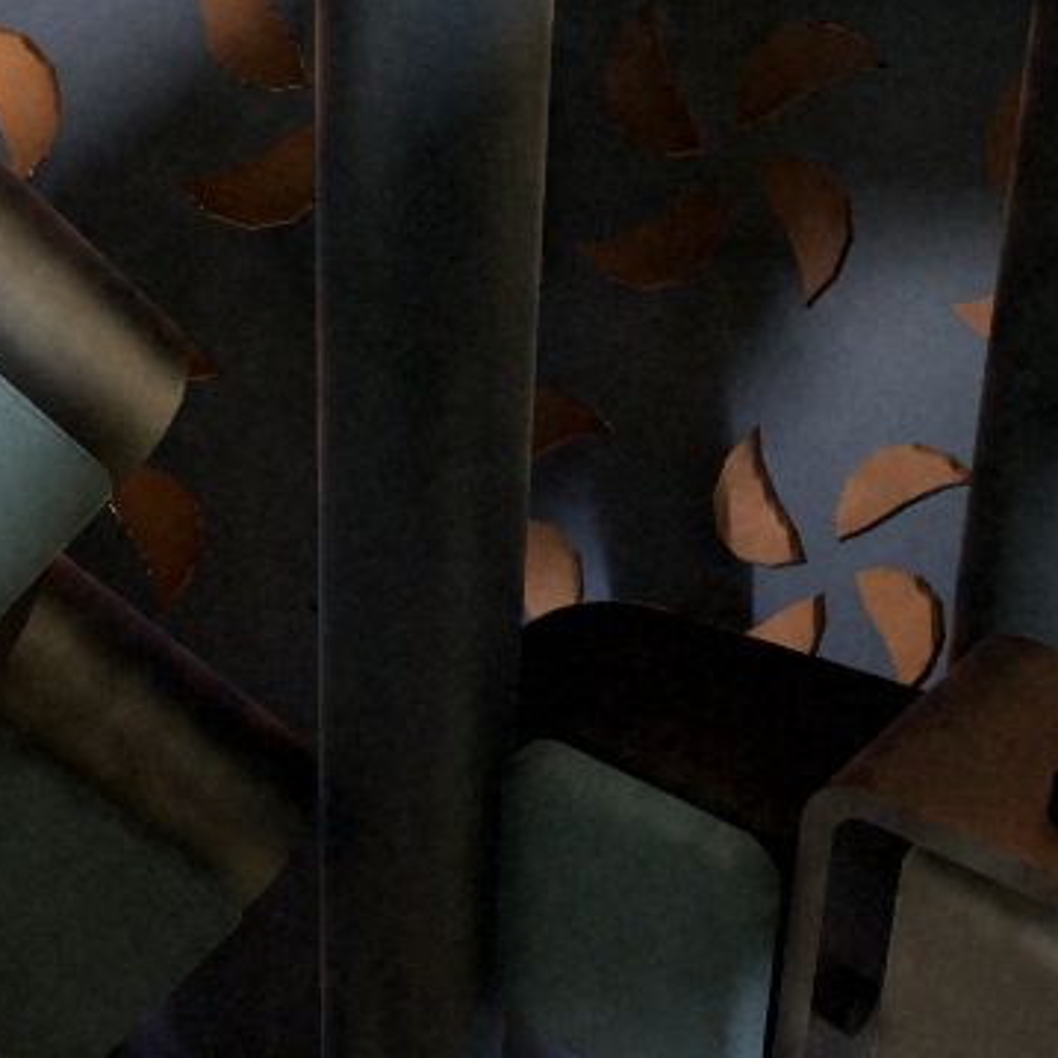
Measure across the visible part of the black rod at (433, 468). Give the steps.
Actual size ≈ 1.2 cm
Opposite edges: (318, 468), (529, 468)
Apparent size = 529 - 318 = 211 px
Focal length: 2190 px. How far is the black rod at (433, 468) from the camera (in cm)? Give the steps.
Depth = focal length * actual size / apparent size = 2190 * 1.2 / 211 = 12.5 cm
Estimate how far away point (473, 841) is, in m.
0.13
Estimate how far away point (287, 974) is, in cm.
20.8
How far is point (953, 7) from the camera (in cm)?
19.4
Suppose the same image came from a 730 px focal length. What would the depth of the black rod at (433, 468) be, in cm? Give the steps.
Depth = focal length * actual size / apparent size = 730 * 1.2 / 211 = 4.2 cm
